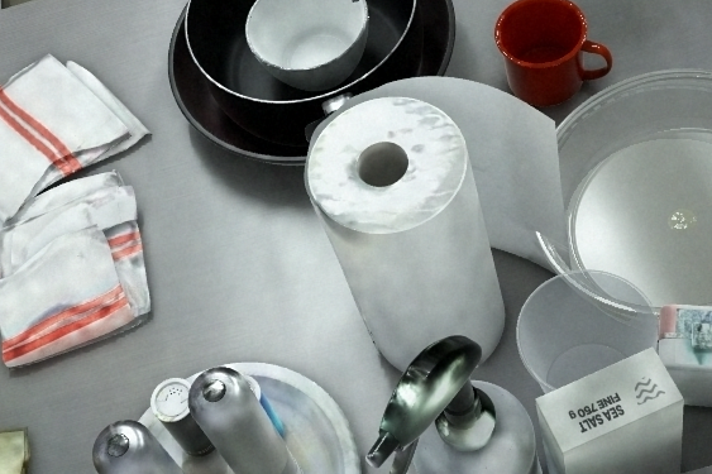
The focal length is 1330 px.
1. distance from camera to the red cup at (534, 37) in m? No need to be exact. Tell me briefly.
About 1.4 meters from the camera.
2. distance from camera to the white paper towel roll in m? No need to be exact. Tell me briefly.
About 1.0 meters from the camera.
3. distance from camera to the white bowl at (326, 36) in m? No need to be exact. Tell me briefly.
About 1.5 meters from the camera.
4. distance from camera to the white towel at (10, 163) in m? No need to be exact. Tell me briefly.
About 1.4 meters from the camera.
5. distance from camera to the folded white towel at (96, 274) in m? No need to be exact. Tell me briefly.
About 1.3 meters from the camera.
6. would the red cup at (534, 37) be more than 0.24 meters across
No.
